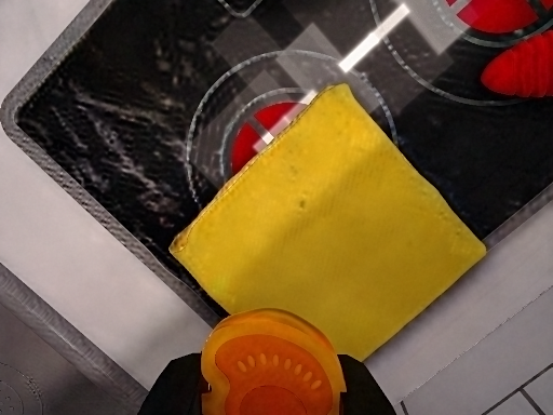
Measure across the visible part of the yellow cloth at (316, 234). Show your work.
Real size ≈ 10.2 cm
Edge pixels: (250, 159), (400, 328)
Size in pixels = √((400 − 250)² + (328 − 159)²) = 226 px
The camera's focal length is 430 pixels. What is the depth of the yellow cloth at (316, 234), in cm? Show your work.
Depth = focal length × real size / size in pixels = 430 × 10.2 / 226 = 19.4 cm
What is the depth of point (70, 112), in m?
0.181
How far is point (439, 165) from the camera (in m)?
0.184
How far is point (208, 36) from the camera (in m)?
0.173
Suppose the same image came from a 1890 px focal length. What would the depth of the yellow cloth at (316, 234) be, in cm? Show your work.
Depth = focal length × real size / size in pixels = 1890 × 10.2 / 226 = 85.3 cm
